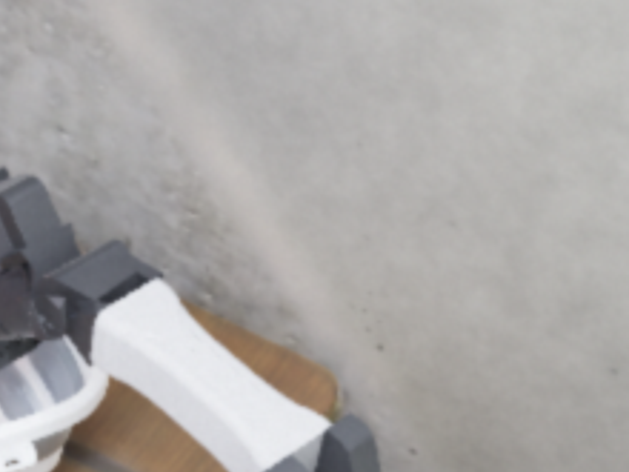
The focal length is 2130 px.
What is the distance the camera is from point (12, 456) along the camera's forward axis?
5.563 feet

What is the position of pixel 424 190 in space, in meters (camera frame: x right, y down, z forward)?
(0.097, -0.040, 1.884)

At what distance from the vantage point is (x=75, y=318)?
1.528 metres

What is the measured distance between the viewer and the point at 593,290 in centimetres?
186.6

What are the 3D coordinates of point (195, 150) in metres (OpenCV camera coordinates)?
(-0.110, -0.080, 1.979)

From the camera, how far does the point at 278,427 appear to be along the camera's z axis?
1.455 metres

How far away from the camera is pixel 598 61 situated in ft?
5.660

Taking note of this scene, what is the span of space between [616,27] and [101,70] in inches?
20.26

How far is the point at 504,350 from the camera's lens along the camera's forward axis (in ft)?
6.408

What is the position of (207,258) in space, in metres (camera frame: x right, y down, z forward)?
(-0.104, 0.022, 2.056)

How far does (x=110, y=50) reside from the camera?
195.4 centimetres

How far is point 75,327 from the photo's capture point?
153.3 cm

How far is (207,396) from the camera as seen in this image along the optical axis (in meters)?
1.471
